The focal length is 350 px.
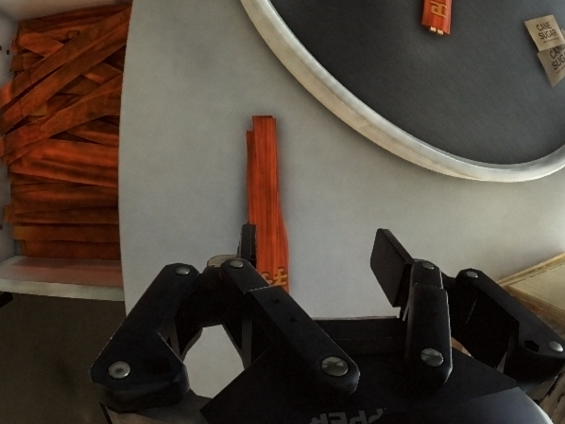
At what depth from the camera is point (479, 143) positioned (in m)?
0.25

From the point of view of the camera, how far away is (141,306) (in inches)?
3.62

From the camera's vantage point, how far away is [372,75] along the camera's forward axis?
233 mm

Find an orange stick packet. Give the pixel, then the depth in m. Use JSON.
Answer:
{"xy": [92, 177], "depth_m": 0.357}

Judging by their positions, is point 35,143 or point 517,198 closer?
point 517,198

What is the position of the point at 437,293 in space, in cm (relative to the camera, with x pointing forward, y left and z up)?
(10.0, -4.9, -2.5)

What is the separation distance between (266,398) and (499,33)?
33.2 centimetres

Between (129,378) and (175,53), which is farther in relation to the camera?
(175,53)

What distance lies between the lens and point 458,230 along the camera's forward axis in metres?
0.28

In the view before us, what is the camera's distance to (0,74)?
0.32 meters

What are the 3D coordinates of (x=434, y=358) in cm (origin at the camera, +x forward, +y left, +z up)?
(7.3, -3.6, -3.5)

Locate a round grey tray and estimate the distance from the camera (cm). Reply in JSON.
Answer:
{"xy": [401, 97], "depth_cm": 23.8}

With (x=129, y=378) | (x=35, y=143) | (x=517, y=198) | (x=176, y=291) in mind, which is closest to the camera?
(x=129, y=378)

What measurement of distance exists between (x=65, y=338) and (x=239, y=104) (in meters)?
1.28

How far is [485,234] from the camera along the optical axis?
284 millimetres

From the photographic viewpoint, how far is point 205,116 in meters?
0.24

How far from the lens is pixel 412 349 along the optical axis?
7.7 cm

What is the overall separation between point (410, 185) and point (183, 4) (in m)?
0.23

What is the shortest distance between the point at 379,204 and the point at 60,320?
1278 millimetres
